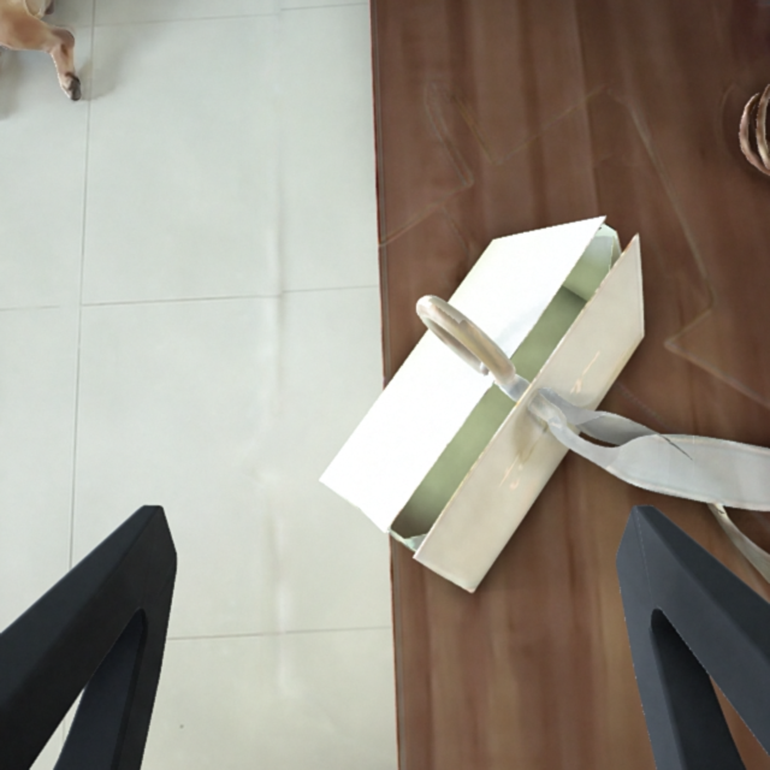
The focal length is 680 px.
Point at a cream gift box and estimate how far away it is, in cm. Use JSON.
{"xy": [450, 456], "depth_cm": 27.8}
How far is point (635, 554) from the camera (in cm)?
10.3
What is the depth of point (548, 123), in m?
0.31
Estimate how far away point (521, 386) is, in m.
0.22
